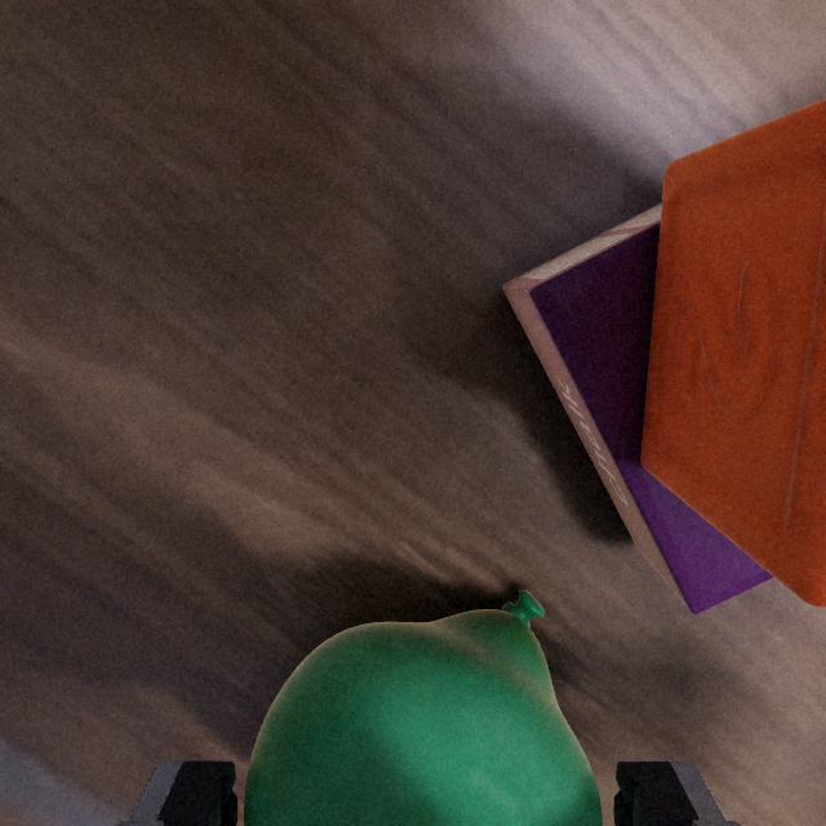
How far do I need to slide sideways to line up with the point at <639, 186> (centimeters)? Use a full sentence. The lateral shift required before the jaws line up with the point at <639, 186> is 4.6 centimeters to the right.
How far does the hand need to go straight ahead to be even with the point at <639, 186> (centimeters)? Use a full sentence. The approach depth from the fingertips to the point at <639, 186> is about 3.1 centimeters.
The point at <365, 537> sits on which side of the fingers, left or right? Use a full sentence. The point at <365, 537> lies to the gripper's left.
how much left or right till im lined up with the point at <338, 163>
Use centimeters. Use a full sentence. To line the gripper up with the point at <338, 163>, it needs to move 1.8 centimeters to the left.
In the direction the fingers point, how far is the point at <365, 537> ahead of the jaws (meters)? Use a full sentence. The approach depth from the fingertips to the point at <365, 537> is about 0.032 meters.
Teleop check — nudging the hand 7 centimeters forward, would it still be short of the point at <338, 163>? no
